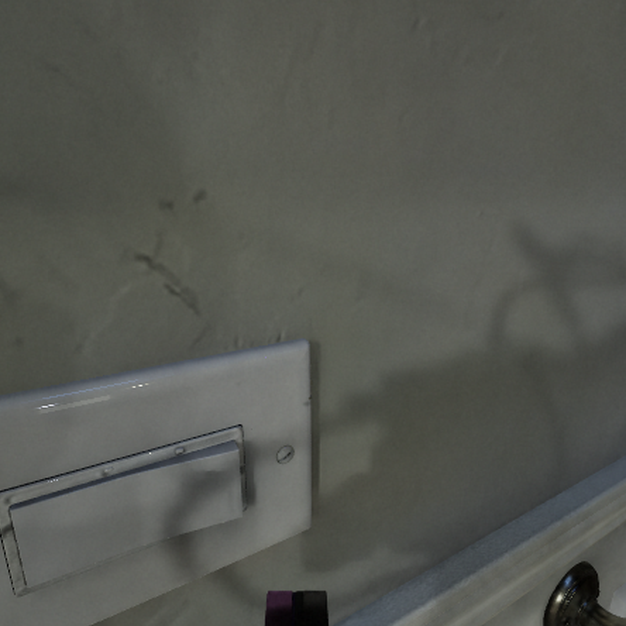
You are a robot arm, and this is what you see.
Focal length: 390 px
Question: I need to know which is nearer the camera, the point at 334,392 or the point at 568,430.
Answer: the point at 334,392

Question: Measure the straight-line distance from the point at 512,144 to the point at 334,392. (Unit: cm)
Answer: about 13.2 cm

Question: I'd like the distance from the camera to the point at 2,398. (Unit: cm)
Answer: about 9.9 cm

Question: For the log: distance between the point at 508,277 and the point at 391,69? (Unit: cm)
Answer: about 11.1 cm

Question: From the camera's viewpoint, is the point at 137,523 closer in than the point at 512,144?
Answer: yes

